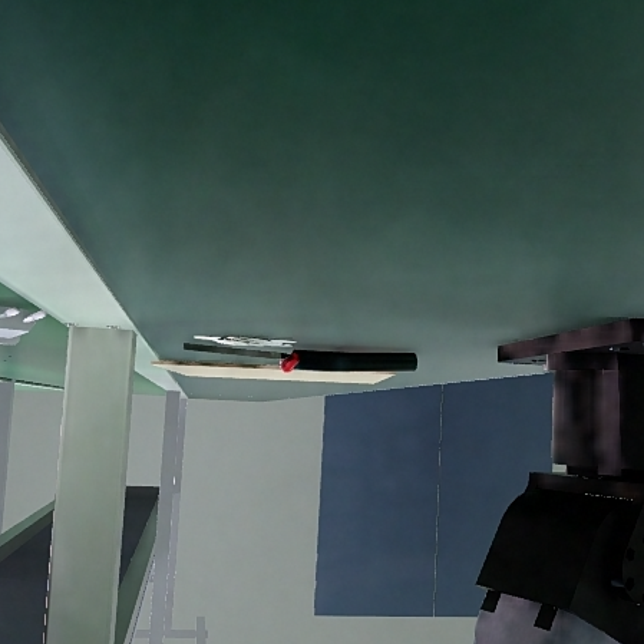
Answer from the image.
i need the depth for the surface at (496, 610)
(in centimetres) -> 46.6 centimetres.
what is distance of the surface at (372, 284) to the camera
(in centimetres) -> 34.6 centimetres.
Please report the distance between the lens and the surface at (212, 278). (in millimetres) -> 354 millimetres.
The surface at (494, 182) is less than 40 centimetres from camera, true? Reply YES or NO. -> YES.
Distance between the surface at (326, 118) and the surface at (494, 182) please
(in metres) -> 0.049 metres.
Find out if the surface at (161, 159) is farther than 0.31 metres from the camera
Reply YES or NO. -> NO.
